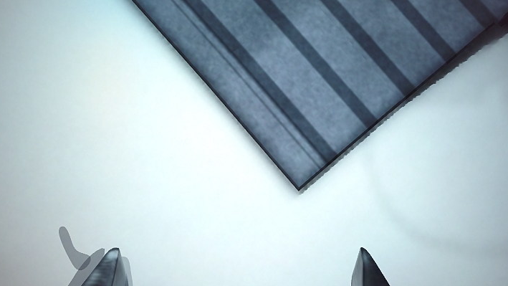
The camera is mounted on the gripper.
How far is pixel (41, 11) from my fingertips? 25.8 cm
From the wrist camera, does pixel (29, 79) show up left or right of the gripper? left
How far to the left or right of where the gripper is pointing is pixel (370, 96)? right by 5.5 cm
